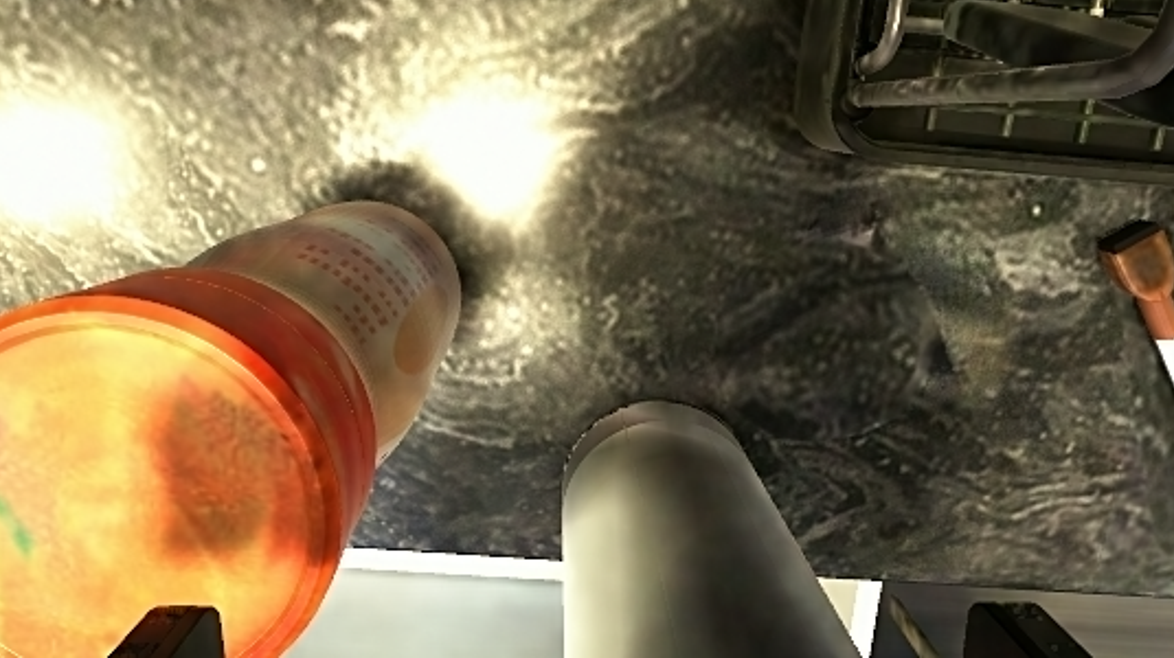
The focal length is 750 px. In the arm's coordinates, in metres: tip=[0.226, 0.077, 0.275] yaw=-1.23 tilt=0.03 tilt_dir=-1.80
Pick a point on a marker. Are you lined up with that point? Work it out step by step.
Marker: pixel (1164, 316)
Where the gripper would land: (567, 290)
Error right in the picture: about 0.227 m
Error up in the picture: about -0.008 m
Picture right, in the arm's axes = (cos(yaw), sin(yaw)) = (cos(-1.23), sin(-1.23)) = (0.334, -0.942)
Picture up, in the arm's axes = (-sin(yaw), cos(yaw)) = (0.942, 0.334)
Move = error right * picture right + error up * picture up = 0.227 * (0.334, -0.942) + (-0.008) * (0.942, 0.334) = (0.068, -0.217) m
New position = tip + move = (0.226, 0.077) + (0.068, -0.217) = (0.294, -0.140) m
Distance to move = sqrt(0.068^2 + (-0.217)^2) = 0.227 m
Lined up (within 0.02 m)? 0.227 >= 0.02, so no
